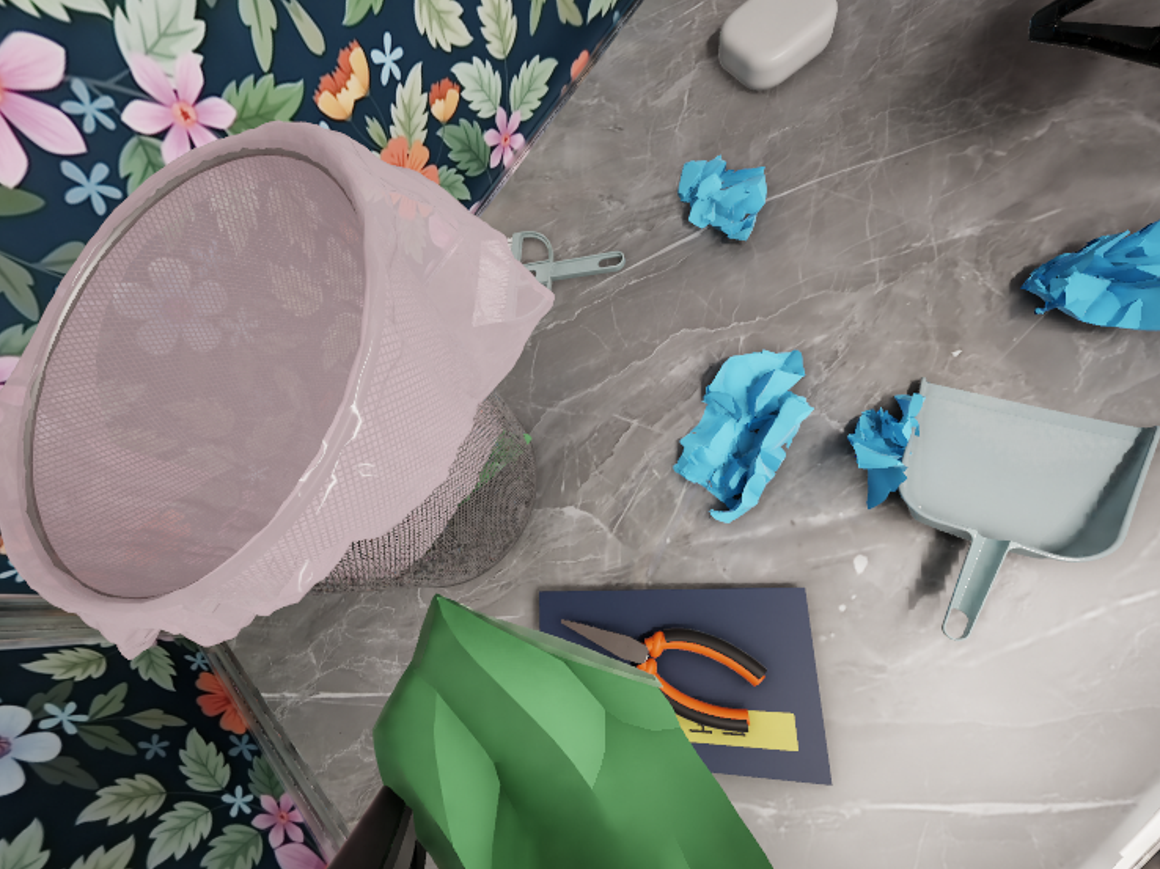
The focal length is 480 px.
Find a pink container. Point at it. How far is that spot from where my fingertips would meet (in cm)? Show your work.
Where the fingertips would meet: at (515, 784), depth ≈ 9.3 cm
Pink container: at (162, 403), depth ≈ 34.7 cm
Forward = object depth - fingertip depth = 34.7 - 9.3 = 25.4 cm
Right of the fingertips ≈ -25.5 cm
Down from the fingertips ≈ -12.6 cm
Distance = sqrt(forward^2 + right^2 + down^2) = sqrt(25.4^2 + (-25.5)^2 + (-12.6)^2) = 38.1 cm
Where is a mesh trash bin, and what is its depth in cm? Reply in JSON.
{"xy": [442, 566], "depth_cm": 36.7}
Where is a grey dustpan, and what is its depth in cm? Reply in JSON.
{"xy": [1074, 511], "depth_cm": 32.1}
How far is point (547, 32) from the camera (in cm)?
52.2
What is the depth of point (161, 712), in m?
0.531
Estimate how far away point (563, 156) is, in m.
0.534
